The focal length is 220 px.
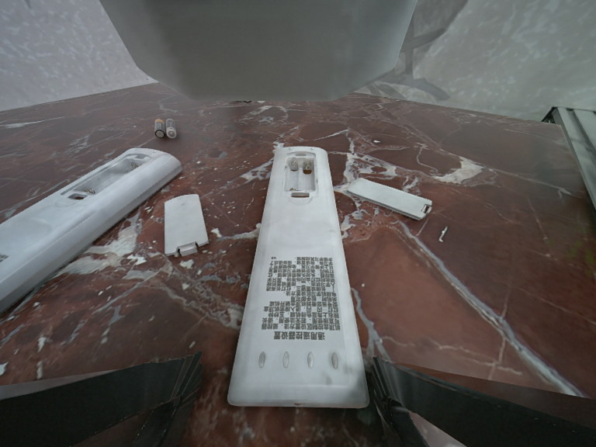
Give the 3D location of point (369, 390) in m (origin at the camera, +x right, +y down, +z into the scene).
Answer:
(0.028, 0.065, 0.085)

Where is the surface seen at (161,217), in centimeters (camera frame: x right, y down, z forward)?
(-10.0, -0.4, 16.1)

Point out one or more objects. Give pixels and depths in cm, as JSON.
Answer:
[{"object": "white remote control", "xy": [303, 263], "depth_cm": 10.7}]

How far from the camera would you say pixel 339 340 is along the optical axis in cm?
8.3

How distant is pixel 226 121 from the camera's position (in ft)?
1.016

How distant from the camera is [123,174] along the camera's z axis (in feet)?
0.605

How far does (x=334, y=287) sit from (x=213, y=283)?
6.7 cm

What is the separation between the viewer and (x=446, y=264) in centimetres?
12.9

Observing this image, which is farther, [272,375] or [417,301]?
[417,301]

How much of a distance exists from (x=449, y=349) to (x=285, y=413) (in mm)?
74

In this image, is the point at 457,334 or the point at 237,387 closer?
the point at 237,387

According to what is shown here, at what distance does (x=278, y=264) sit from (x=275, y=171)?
0.285 ft

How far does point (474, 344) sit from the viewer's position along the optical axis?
9.7 centimetres

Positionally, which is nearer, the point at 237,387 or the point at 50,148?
the point at 237,387

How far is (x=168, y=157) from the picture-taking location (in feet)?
0.616

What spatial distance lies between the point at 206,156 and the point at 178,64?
23.0 centimetres

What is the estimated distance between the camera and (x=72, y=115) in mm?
333

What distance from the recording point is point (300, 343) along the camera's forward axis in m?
0.082
